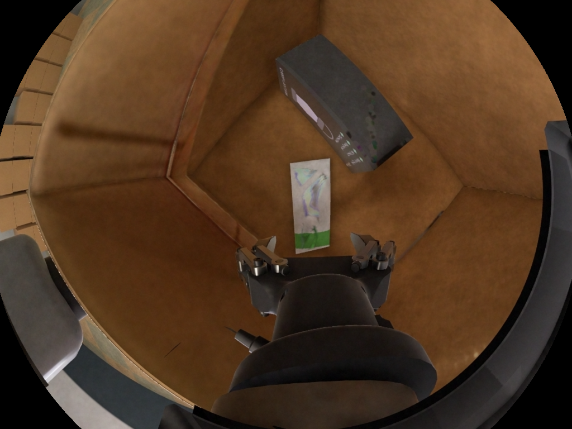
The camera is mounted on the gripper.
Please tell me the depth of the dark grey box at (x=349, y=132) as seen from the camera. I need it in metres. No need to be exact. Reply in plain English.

Roughly 0.20 m.

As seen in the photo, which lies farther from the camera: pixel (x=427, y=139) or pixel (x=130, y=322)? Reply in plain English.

Farther: pixel (x=427, y=139)

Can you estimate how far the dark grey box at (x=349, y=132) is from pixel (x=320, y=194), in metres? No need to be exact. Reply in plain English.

Somewhere around 0.11 m.

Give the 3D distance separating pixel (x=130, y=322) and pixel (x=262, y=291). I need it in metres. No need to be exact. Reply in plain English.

Somewhere around 0.09 m.

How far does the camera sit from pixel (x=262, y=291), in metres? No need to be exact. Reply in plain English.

I'd say 0.11 m.

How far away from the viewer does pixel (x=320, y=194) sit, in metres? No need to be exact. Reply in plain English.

Estimated at 0.29 m.

